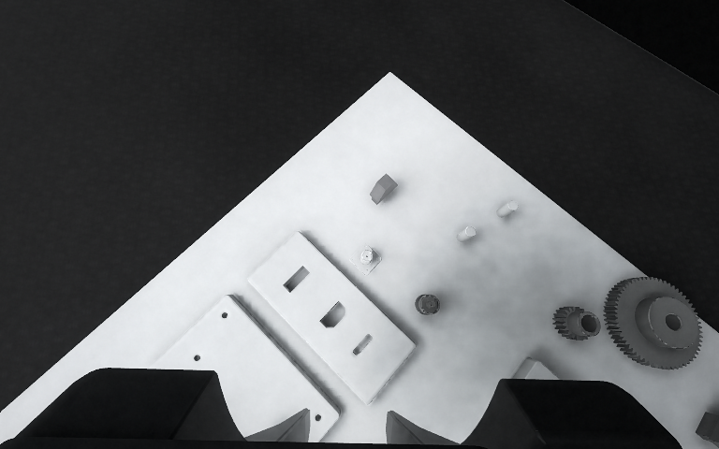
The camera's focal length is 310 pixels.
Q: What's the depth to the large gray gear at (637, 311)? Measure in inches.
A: 8.5 inches
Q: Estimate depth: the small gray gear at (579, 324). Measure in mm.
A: 203 millimetres
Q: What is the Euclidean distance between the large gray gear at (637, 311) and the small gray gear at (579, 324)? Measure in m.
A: 0.052 metres
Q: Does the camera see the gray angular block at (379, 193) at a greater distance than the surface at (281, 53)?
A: no
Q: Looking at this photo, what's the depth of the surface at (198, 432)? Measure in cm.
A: 4.3 centimetres
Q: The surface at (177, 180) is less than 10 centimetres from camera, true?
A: no
